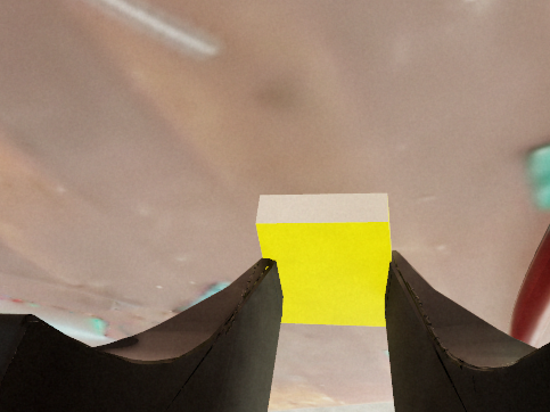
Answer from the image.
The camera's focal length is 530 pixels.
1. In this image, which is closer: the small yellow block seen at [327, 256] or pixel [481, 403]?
pixel [481, 403]
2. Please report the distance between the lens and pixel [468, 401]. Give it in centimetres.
5.8cm
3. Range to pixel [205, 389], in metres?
0.079m
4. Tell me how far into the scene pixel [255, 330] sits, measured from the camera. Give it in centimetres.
11.3cm
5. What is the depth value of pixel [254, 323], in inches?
4.4in
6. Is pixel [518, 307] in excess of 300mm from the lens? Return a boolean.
false
